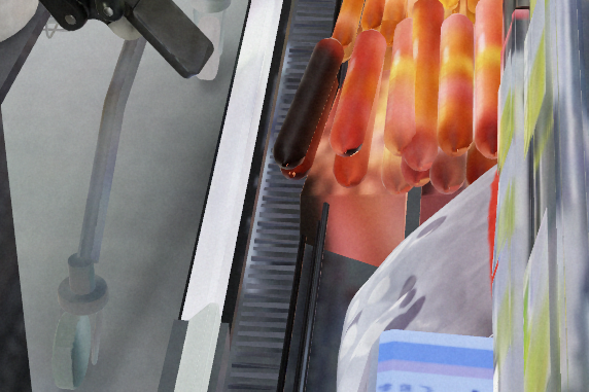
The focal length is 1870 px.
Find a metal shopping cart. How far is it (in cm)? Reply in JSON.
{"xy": [75, 326], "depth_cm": 187.8}
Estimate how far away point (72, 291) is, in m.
1.887
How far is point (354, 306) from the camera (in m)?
1.394
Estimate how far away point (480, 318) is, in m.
1.229
